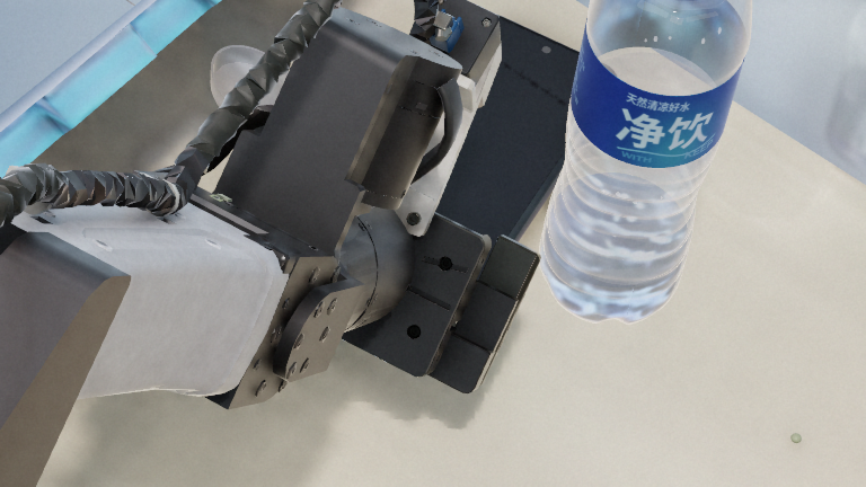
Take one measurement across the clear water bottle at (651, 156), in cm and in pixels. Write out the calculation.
Actual size ~ 6.1 cm
Edge pixels: (566, 139), (709, 169)
Apparent size = sqrt((709 - 566)**2 + (169 - 139)**2) = 146 px
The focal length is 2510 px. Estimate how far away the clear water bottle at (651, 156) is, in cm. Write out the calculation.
Distance from the camera = focal length * actual size / apparent size = 2510 * 6.1 / 146 = 104.9 cm
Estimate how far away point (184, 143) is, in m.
1.166
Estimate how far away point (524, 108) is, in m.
1.180
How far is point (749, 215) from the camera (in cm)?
117.1
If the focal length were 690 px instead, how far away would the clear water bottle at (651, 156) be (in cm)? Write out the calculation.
Distance from the camera = focal length * actual size / apparent size = 690 * 6.1 / 146 = 28.8 cm
